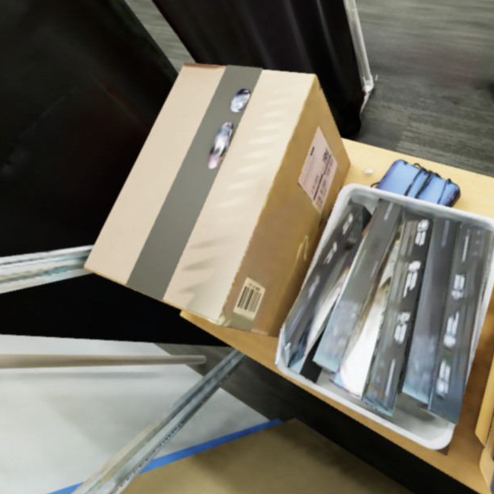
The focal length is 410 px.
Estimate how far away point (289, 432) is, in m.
1.403
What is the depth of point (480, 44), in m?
1.965
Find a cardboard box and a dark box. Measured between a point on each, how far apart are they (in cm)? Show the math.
Cardboard box: at (187, 225), depth ≈ 58.9 cm
Dark box: at (447, 391), depth ≈ 51.6 cm
Gap across the image ≈ 40.5 cm
Depth gap = 58.9 - 51.6 = 7.3 cm
Straight-line distance = √(gap across the image² + depth gap²) = √(40.5² + 7.3²) = 41.2 cm
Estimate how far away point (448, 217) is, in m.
0.650
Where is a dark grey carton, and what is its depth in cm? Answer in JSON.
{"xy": [402, 271], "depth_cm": 61.4}
